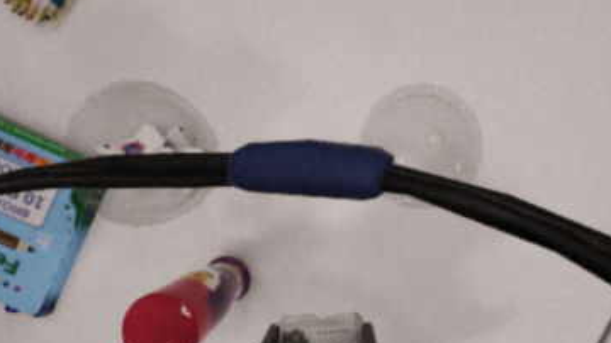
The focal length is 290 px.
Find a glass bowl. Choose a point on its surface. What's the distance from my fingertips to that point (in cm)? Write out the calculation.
Where the fingertips would meet: at (321, 339), depth ≈ 17.2 cm
Glass bowl: at (102, 119), depth ≈ 26.5 cm
Ahead = object depth − fingertip depth = 26.5 − 17.2 = 9.3 cm
Right of the fingertips ≈ -20.4 cm
Down from the fingertips ≈ -15.4 cm
Distance = √(ahead² + right² + down²) = √(9.3² + (-20.4)² + (-15.4)²) = 27.2 cm
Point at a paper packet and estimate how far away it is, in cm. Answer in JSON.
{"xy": [319, 340], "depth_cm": 15.8}
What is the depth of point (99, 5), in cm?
29.6
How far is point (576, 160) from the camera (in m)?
0.309
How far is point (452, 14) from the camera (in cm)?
30.2
